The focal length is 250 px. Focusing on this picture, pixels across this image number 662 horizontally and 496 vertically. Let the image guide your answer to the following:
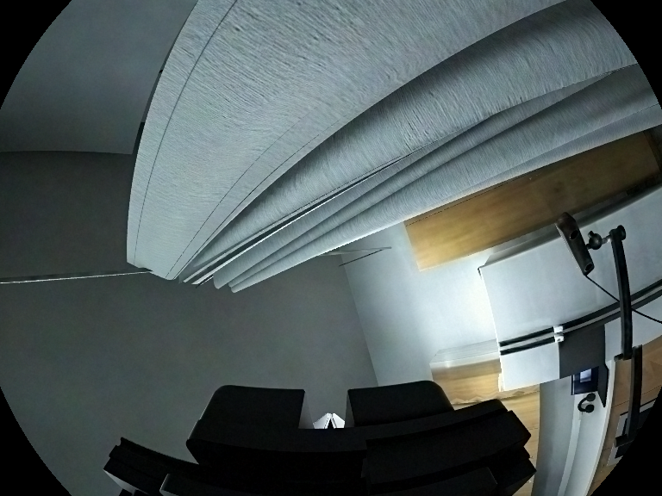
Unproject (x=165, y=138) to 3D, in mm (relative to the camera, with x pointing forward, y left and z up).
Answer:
(287, 249, 165)

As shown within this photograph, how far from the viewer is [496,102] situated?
238mm

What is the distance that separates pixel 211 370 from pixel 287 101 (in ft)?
6.015

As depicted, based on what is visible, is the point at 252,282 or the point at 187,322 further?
the point at 187,322

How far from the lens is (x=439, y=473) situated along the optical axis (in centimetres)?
2.3

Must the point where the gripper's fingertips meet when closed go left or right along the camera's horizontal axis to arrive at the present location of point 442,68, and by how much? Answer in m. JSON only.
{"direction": "right", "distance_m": 0.163}

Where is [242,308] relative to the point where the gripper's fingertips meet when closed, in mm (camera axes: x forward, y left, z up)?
(1759, 720, -388)

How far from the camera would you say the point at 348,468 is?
3.2 centimetres

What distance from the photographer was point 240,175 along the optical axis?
1.361 ft

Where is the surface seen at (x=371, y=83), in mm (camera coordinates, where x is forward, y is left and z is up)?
(246, -49, 196)

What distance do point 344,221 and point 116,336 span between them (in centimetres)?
158.7

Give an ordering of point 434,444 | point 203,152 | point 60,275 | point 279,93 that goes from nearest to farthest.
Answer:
point 434,444 → point 279,93 → point 203,152 → point 60,275

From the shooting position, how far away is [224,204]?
0.497m

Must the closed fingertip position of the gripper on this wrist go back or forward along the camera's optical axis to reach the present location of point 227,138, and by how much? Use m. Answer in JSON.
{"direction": "forward", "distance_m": 0.170}

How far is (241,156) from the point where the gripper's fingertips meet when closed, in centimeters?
36.9

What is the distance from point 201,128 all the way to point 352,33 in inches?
8.93

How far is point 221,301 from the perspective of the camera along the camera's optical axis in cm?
177.2

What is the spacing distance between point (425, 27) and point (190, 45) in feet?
0.810

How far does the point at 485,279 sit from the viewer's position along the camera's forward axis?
118.7 cm

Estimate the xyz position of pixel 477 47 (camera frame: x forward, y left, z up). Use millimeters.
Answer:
(227, -212, 289)

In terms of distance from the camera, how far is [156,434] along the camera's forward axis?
1000mm

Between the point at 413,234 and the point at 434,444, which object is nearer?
the point at 434,444

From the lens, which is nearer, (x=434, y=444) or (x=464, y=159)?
(x=434, y=444)

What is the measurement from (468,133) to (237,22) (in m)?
0.504

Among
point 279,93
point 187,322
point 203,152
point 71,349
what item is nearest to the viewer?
point 279,93

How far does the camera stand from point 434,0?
0.431ft

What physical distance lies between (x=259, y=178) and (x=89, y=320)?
1.592 metres
